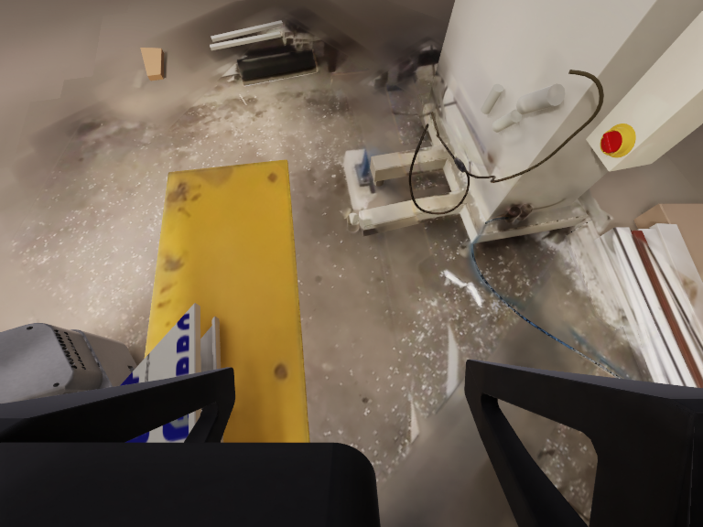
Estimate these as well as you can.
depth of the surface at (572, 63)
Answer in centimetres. Looks like 71.4 centimetres.
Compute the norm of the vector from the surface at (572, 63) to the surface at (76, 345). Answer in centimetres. Around 144.4 centimetres, point to point.
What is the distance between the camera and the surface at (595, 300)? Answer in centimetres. Approximately 121.4 centimetres.
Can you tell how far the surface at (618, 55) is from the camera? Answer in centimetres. 62.5 centimetres.
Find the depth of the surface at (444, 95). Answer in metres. Maybe 1.311 metres.
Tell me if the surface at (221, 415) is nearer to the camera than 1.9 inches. Nope
